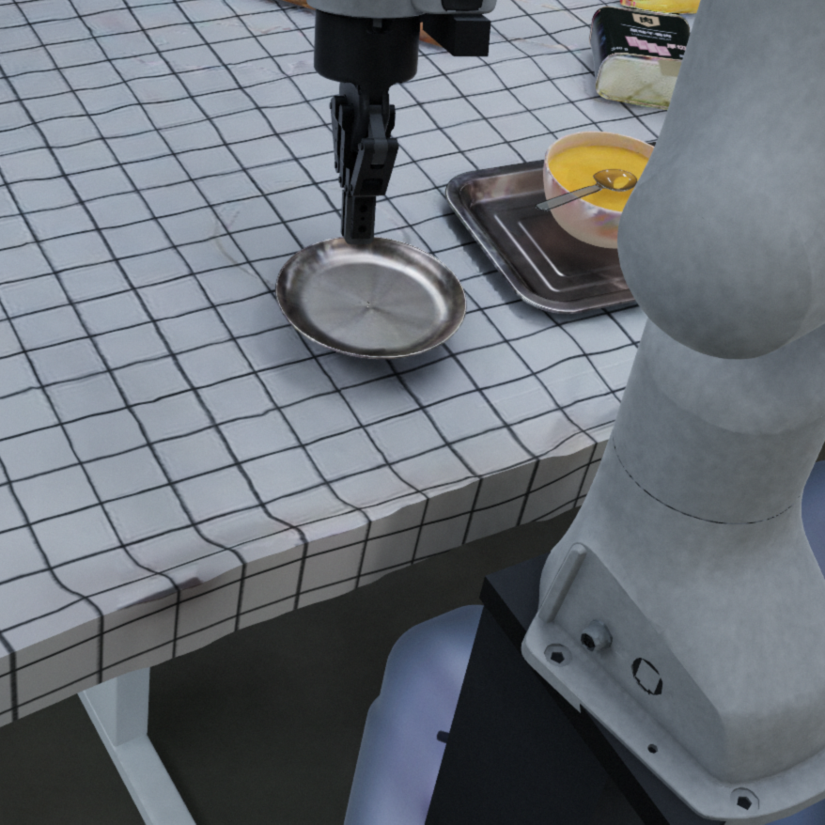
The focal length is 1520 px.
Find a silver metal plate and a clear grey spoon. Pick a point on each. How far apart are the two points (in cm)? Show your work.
Silver metal plate: at (324, 287), depth ≈ 111.7 cm
Clear grey spoon: at (604, 180), depth ≈ 123.5 cm
Offset across the image ≈ 24.1 cm
Depth offset = 123.5 - 111.7 = 11.8 cm
Straight-line distance = sqrt(offset across the image^2 + depth offset^2) = sqrt(24.1^2 + 11.8^2) = 26.8 cm
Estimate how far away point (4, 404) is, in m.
1.026
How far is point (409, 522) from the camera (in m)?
1.022
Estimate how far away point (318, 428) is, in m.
1.048
